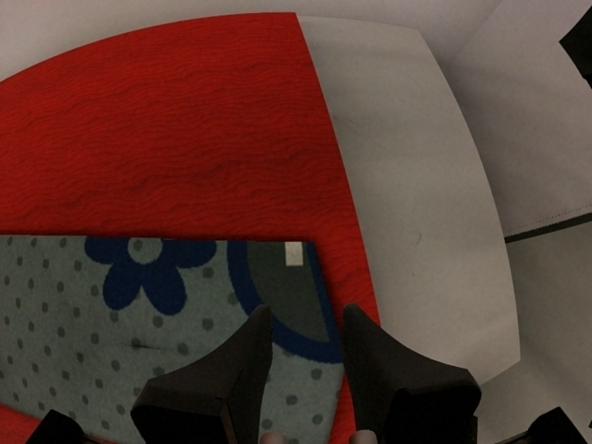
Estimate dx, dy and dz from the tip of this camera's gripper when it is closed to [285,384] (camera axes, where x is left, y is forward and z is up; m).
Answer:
(0.012, 0.057, -0.065)

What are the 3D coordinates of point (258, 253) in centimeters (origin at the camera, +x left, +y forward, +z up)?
(2.7, 20.2, -2.2)

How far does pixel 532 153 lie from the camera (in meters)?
0.383

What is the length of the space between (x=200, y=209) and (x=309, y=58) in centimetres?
19.1

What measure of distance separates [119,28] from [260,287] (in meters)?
0.453

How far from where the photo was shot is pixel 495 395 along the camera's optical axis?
1.872 ft

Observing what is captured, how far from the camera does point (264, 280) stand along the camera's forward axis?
196 mm

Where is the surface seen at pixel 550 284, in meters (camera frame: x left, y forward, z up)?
(-0.542, 0.431, -0.132)

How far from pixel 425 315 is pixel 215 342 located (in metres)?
0.239

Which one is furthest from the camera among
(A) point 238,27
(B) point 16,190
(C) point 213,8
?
(C) point 213,8

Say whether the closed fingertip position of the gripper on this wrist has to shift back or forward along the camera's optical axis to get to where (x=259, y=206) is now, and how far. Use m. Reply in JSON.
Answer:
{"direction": "forward", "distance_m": 0.103}

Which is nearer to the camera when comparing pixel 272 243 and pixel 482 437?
pixel 272 243

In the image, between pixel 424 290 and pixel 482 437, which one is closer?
pixel 424 290

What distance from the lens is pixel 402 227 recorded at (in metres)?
0.320

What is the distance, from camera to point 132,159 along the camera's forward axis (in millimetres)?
212

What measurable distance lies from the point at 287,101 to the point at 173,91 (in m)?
0.109

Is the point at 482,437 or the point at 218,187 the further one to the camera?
the point at 482,437

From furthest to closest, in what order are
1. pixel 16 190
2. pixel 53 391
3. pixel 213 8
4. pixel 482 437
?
pixel 482 437 > pixel 213 8 > pixel 16 190 > pixel 53 391

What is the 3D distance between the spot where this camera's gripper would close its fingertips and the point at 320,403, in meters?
0.101

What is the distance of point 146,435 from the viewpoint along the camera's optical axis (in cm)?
4.8

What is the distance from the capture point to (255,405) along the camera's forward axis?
79mm

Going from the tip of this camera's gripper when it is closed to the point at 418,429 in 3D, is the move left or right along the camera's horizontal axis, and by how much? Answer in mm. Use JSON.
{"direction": "right", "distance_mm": 23}

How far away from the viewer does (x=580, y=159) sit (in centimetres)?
28.4

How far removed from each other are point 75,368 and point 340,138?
0.360 m

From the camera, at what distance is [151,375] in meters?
0.161

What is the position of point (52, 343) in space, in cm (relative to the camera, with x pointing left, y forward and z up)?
(19.4, 15.6, -9.7)

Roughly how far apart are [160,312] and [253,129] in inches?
6.46
